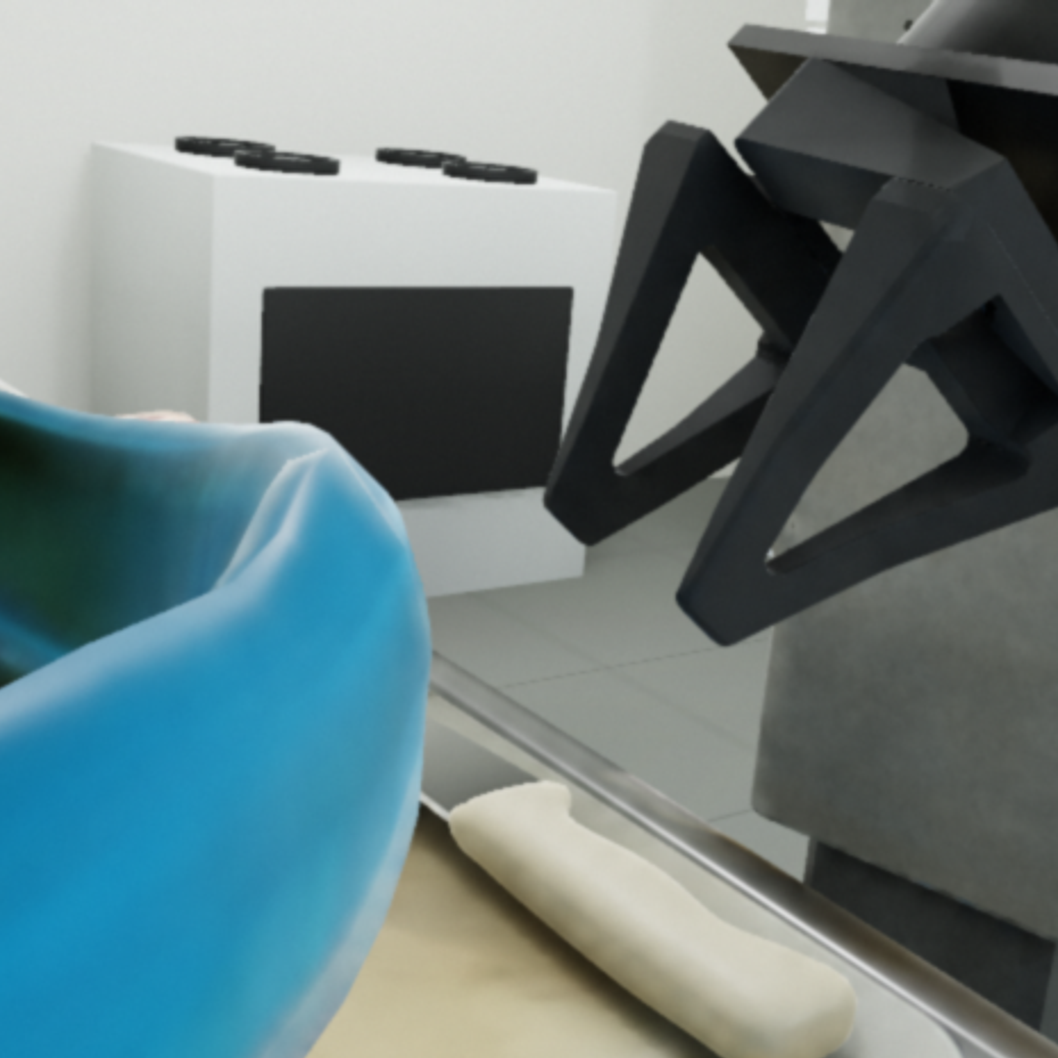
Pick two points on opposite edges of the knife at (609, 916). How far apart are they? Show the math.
Real span ~ 2.9 cm
Edges: (584, 955), (648, 861)
Span in the image = sqrt((648 - 584)**2 + (955 - 861)**2) = 114 px
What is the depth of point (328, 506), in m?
0.175
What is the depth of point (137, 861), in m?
0.121
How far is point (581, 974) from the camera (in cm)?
40.4
